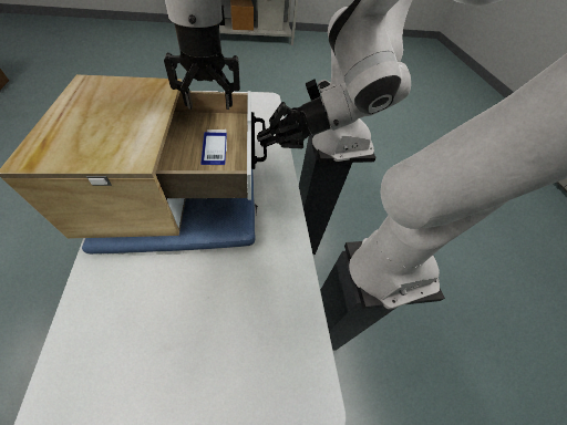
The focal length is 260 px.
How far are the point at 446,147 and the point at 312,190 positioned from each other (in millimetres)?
730

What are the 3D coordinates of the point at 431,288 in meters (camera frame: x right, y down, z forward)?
(0.361, 0.185, 0.638)

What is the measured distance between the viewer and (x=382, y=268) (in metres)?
0.552

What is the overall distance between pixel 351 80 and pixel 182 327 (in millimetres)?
598

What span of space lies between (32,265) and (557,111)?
1.908m

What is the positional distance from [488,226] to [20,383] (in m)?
2.616

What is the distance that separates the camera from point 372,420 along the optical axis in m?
1.078

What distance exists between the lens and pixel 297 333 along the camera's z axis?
22.33 inches

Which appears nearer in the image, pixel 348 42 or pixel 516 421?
pixel 348 42

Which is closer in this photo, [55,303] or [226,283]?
[226,283]

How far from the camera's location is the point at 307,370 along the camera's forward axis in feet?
1.731

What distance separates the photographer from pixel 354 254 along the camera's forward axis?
67.1 cm

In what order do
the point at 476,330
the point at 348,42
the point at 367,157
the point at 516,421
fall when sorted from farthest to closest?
the point at 476,330, the point at 516,421, the point at 367,157, the point at 348,42

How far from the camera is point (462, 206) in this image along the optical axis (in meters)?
0.323

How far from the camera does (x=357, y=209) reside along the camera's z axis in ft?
5.744

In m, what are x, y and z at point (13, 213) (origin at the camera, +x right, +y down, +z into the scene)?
(-1.544, 0.003, 1.496)

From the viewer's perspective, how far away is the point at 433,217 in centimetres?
33.4
